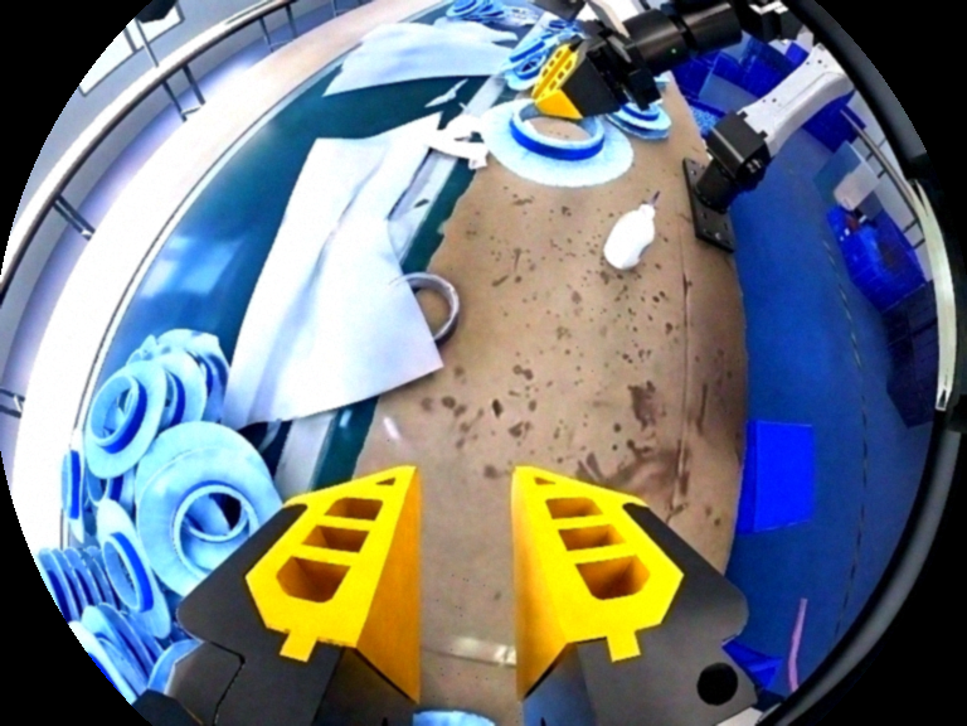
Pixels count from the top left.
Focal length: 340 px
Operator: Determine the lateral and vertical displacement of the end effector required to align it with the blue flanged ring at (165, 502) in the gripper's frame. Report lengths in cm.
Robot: left 23.1 / down 9.4
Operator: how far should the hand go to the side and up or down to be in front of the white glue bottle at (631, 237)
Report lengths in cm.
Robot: right 16.4 / up 4.6
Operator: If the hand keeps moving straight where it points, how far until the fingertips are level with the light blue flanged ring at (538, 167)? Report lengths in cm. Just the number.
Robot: 20.1
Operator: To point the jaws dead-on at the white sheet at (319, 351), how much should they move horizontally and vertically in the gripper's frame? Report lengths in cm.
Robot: left 14.5 / down 5.4
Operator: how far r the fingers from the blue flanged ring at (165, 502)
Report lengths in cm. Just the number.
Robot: 25.2
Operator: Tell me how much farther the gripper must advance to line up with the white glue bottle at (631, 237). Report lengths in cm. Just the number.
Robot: 25.9
